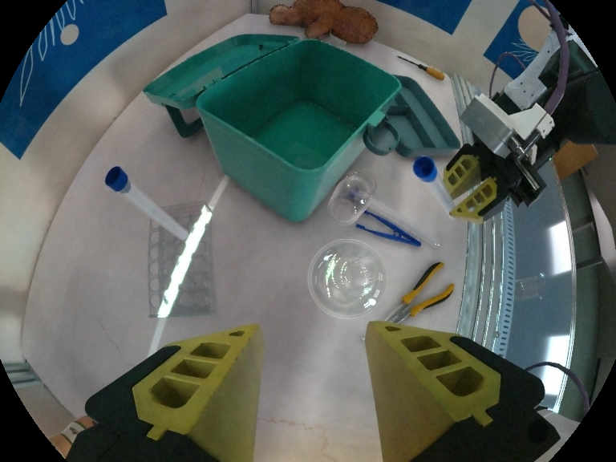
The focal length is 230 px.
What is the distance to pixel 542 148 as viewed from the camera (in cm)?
12.6

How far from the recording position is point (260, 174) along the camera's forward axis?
22.0 centimetres

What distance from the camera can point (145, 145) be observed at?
0.300 m

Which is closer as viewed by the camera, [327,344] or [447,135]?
[327,344]

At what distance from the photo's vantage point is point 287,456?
0.189 metres

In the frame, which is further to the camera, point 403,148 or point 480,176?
point 403,148

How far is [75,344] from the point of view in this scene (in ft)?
0.605

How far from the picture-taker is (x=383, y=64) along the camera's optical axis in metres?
0.462

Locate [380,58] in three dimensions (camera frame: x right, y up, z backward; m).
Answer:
(0.195, 0.464, -0.474)

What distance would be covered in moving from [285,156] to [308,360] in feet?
0.892

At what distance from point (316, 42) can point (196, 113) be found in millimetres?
230

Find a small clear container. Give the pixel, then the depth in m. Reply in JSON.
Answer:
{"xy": [352, 200], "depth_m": 0.242}

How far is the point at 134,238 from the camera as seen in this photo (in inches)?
9.96

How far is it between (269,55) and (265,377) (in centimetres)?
38.6

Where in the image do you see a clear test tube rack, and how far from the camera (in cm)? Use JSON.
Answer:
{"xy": [196, 220], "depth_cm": 26.7}

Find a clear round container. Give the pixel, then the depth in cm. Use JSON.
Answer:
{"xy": [334, 276], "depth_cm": 22.3}

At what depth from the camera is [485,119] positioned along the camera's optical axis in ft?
0.380

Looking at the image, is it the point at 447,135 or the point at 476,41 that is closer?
the point at 447,135

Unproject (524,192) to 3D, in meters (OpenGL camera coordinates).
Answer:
(0.208, 0.036, -0.148)

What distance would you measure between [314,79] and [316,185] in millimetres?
237

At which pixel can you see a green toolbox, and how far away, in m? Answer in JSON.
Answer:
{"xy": [307, 140], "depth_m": 0.334}
